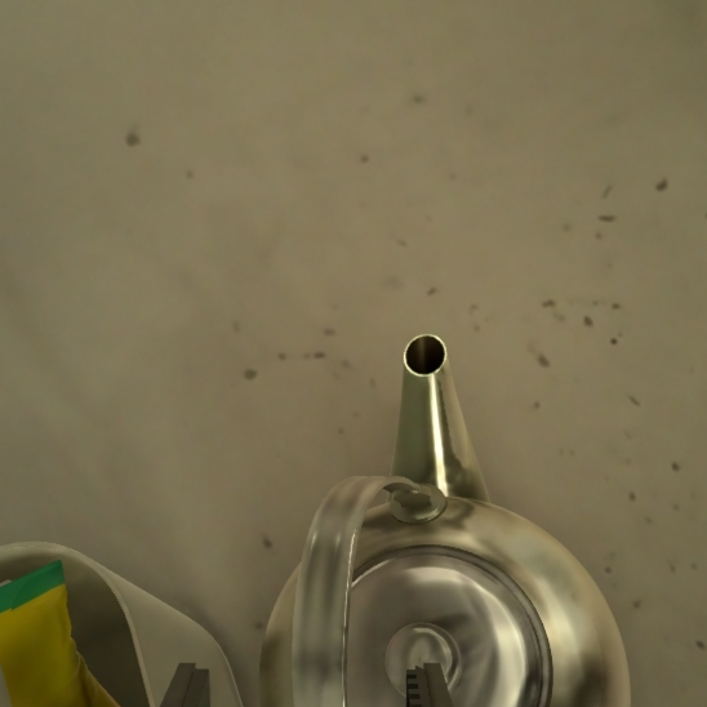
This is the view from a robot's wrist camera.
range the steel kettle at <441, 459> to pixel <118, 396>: 19.2cm
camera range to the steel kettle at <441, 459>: 32.3cm
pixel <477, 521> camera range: 30.6cm
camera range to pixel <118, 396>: 44.8cm
